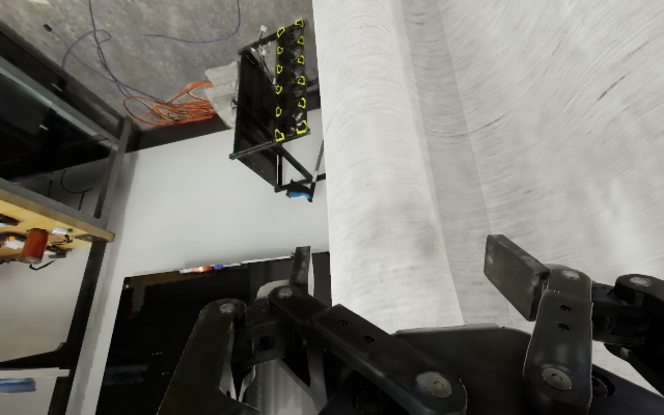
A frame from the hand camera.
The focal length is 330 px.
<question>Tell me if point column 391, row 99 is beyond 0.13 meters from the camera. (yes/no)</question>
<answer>Yes</answer>
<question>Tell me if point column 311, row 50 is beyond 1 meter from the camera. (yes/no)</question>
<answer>Yes</answer>
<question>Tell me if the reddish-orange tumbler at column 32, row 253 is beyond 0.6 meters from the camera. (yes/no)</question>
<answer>Yes</answer>
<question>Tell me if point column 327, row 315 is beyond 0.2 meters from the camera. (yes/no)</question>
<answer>No</answer>
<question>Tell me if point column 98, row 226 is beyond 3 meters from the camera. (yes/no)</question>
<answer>No</answer>
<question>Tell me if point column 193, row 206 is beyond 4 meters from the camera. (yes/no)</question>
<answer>No</answer>
